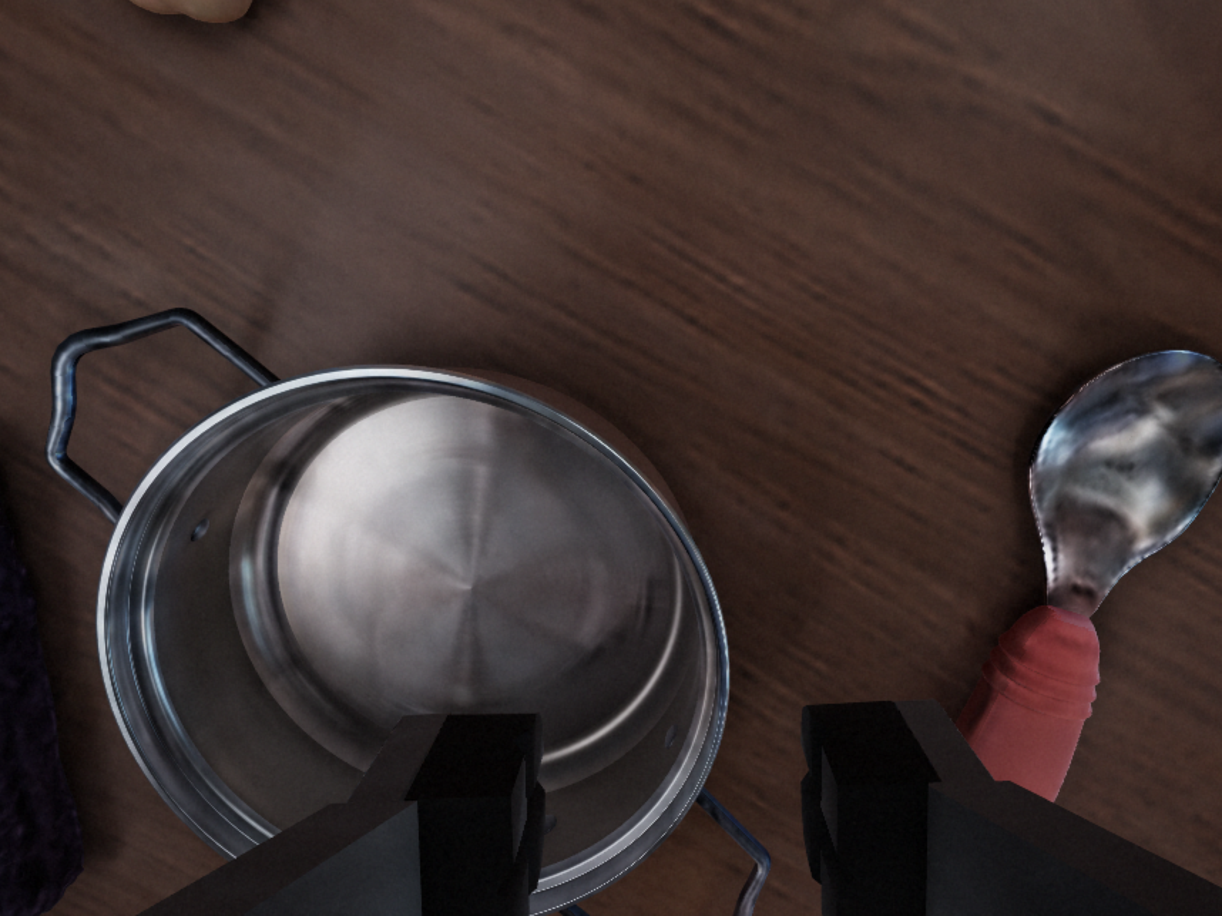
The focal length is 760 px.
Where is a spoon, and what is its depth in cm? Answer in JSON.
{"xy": [1127, 495], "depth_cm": 13.9}
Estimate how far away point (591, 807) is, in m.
0.142
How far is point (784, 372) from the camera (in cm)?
13.8
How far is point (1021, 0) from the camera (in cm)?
12.3
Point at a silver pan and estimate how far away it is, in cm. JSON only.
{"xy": [289, 506], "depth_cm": 14.5}
